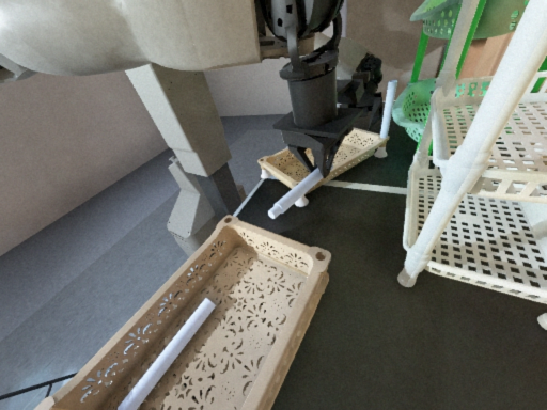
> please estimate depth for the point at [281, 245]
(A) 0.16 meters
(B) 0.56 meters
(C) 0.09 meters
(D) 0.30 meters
(D)
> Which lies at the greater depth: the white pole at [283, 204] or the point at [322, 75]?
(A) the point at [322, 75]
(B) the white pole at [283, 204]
(B)
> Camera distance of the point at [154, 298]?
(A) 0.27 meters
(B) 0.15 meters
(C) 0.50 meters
(A)
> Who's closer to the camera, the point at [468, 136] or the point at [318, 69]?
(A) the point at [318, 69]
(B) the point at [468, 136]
(B)
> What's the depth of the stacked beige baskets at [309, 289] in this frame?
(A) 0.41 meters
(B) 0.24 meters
(B)
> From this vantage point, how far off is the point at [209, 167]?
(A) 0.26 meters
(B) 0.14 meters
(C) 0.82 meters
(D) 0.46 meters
(C)
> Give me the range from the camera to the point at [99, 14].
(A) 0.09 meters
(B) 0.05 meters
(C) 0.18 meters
(C)
